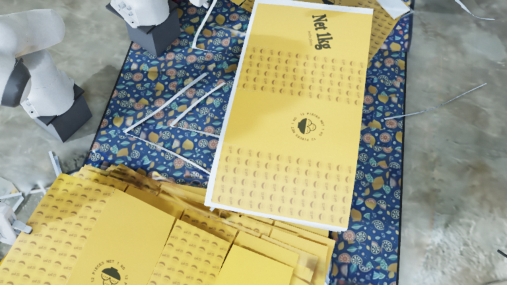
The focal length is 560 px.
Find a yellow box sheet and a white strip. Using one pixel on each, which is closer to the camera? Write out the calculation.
Yellow box sheet: pixel (293, 136), depth ≈ 166.8 cm
White strip: pixel (171, 99), depth ≈ 199.9 cm
Comparison: 166.8 < 199.9
Closer to the camera: yellow box sheet
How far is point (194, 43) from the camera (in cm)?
216.1
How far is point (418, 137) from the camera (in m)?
1.981
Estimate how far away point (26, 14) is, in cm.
149.6
